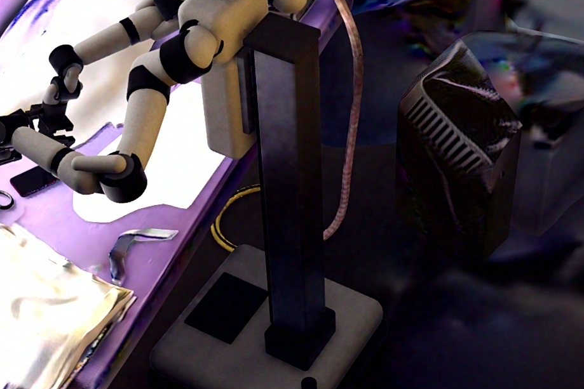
need width of the dark basket at (481, 129)
Report lengths in m. Just the number.
=> 0.36
Need to know how long the dark basket at (481, 129) is before moving on. Report lengths in m. Just the number.
=> 0.60
How far do you reckon the dark basket at (481, 129) is from the grey fabric strip at (115, 265) in m? Just the number.
=> 1.18
